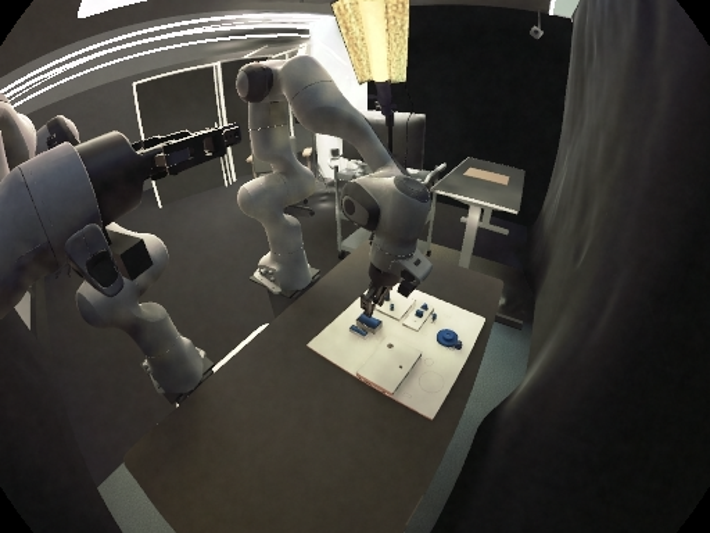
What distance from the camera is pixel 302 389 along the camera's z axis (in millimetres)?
650

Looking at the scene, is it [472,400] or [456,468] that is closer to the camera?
[456,468]

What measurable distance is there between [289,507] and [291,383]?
1.011ft

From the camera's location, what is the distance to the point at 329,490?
0.446m

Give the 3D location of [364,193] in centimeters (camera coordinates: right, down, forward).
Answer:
(1.6, -13.3, 51.4)

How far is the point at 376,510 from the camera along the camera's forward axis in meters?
0.410

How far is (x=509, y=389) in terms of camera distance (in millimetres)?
1452

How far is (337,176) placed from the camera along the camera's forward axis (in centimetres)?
218.2

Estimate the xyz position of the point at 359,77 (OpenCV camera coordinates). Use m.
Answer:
(0.013, -0.493, 0.638)

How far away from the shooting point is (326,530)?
0.374 meters

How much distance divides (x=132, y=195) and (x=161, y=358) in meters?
0.539

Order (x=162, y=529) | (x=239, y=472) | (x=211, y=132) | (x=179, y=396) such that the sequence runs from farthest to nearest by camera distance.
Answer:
(x=162, y=529)
(x=179, y=396)
(x=239, y=472)
(x=211, y=132)

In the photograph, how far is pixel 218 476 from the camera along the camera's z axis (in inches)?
17.62

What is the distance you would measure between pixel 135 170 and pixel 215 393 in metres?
0.631

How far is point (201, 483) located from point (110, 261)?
1.803 ft

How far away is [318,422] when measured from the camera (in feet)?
1.892

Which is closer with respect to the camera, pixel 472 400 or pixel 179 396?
pixel 179 396
